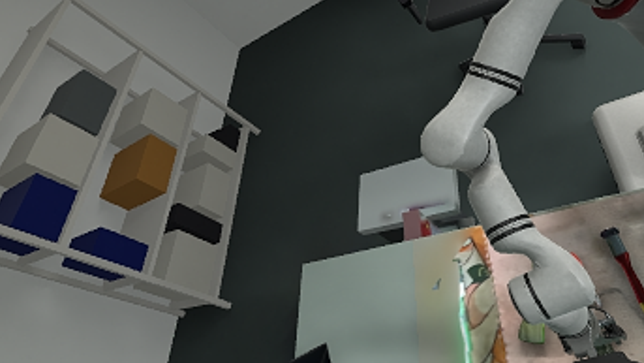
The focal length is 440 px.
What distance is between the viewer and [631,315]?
0.753 m

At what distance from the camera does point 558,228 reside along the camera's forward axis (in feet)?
2.888

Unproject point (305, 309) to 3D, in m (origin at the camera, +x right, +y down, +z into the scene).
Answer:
(-0.036, 0.330, 1.200)

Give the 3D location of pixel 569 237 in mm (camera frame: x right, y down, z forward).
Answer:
(488, 106, 860)

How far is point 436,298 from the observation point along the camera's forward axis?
38.73 inches

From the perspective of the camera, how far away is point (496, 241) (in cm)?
55.3

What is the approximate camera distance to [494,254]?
36.96 inches

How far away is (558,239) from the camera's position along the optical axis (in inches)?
34.33

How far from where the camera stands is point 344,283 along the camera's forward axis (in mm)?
1157

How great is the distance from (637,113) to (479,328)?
924mm

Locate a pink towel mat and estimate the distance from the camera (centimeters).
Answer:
(564, 226), 87.5 centimeters

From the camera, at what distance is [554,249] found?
1.709 feet
